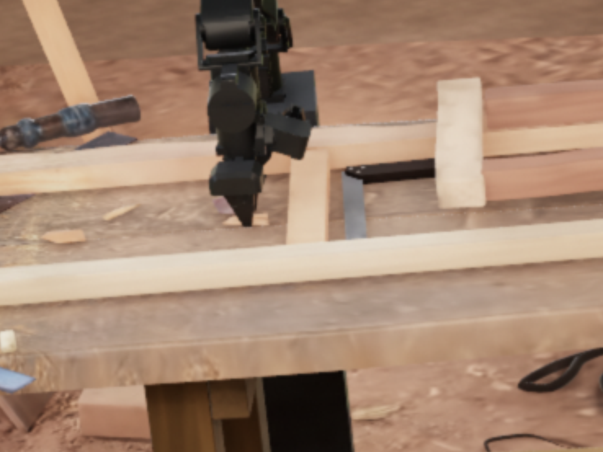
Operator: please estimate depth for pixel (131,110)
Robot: 4.74 meters
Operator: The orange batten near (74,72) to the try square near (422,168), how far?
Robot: 1.39 meters
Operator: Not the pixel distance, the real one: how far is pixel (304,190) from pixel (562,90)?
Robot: 0.35 meters
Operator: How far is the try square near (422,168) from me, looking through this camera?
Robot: 4.49 meters
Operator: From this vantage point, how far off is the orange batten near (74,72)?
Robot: 5.77 meters
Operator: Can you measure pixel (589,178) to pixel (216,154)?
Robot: 0.45 meters
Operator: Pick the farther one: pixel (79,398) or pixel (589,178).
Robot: pixel (79,398)
